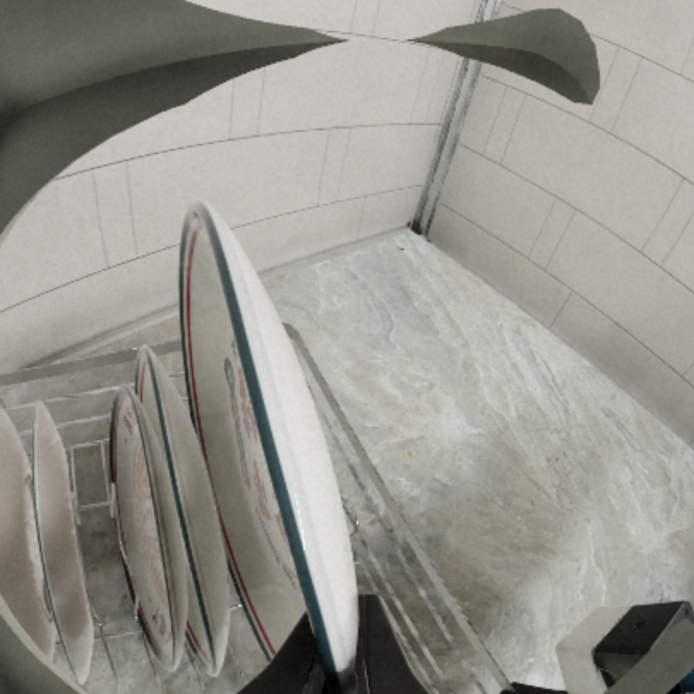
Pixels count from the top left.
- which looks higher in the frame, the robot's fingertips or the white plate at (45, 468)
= The white plate at (45, 468)
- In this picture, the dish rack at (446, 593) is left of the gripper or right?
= right
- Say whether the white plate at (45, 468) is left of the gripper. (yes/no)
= Yes
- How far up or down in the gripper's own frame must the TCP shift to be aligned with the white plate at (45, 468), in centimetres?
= down 1.4
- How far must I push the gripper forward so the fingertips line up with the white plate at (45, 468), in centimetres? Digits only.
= 5.8
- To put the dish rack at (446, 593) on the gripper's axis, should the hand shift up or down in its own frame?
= down
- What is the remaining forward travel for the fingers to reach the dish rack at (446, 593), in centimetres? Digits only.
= 9.6
